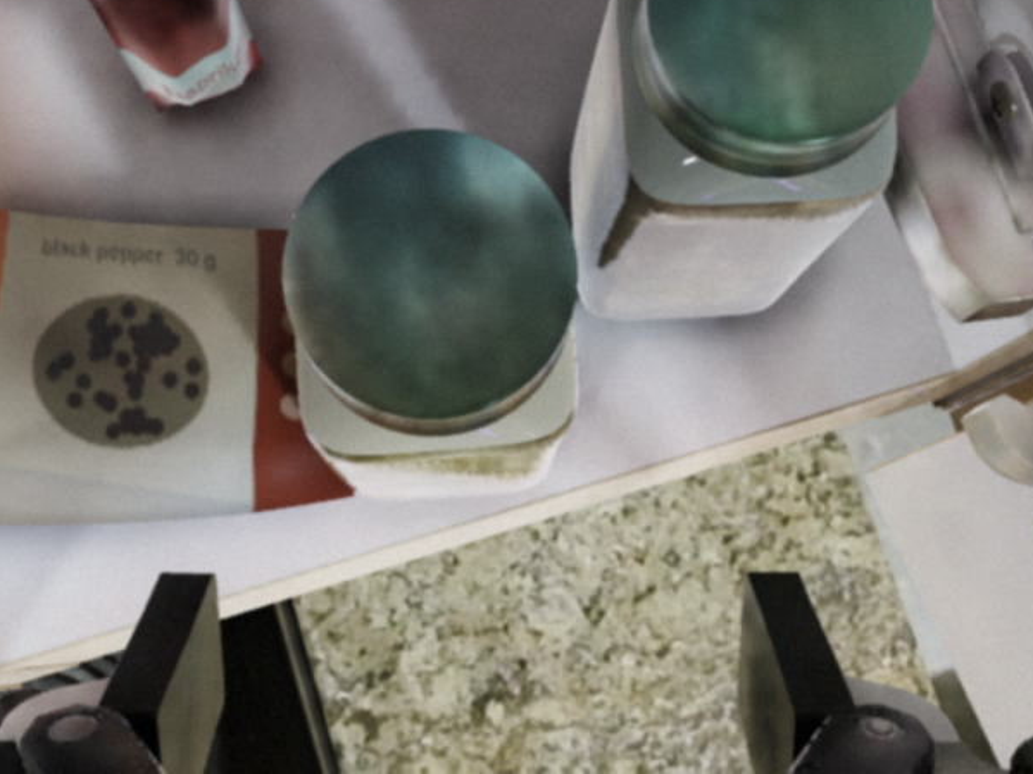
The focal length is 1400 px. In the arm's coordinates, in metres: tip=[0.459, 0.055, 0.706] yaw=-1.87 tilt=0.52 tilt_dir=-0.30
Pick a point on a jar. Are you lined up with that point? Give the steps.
Jar: at (702, 185)
Going straight down, the gripper lands at: (488, 619)
Error right in the picture ~ 0.035 m
Error up in the picture ~ 0.065 m
Picture right, in the arm's axes = (cos(yaw), sin(yaw)) = (cos(-1.87), sin(-1.87)) = (-0.295, -0.956)
Picture up, in the arm's axes = (-sin(yaw), cos(yaw)) = (0.956, -0.295)
Move = error right * picture right + error up * picture up = 0.035 * (-0.295, -0.956) + 0.065 * (0.956, -0.295) = (0.052, -0.053) m
New position = tip + move = (0.459, 0.055) + (0.052, -0.053) = (0.511, 0.002) m
Distance to move = sqrt(0.052**2 + (-0.053)**2) = 0.074 m
Lined up (within 0.02 m)? 0.074 >= 0.02, so no
